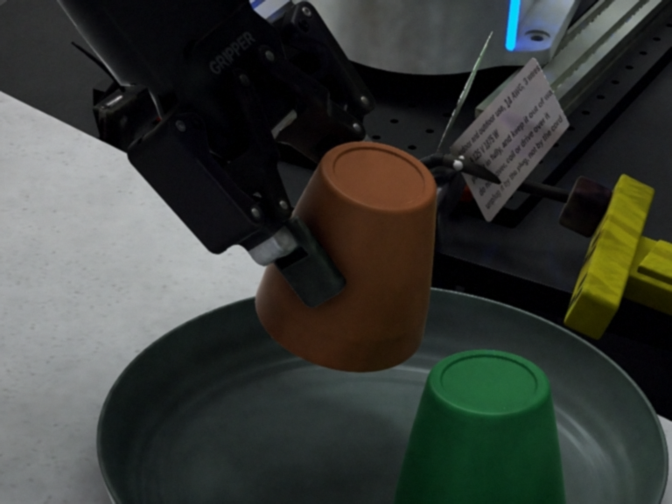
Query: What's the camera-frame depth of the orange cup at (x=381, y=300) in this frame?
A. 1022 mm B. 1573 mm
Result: A. 1022 mm
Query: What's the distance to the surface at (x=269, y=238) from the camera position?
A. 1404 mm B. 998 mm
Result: B. 998 mm
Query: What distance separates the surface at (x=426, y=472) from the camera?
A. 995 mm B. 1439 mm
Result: A. 995 mm
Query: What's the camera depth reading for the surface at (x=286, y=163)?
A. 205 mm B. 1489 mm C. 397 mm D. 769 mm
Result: B. 1489 mm
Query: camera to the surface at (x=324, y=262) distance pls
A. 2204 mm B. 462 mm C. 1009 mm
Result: C. 1009 mm
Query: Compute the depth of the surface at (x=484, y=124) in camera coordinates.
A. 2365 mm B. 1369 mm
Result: B. 1369 mm
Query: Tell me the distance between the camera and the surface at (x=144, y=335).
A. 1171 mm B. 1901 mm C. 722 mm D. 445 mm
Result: A. 1171 mm
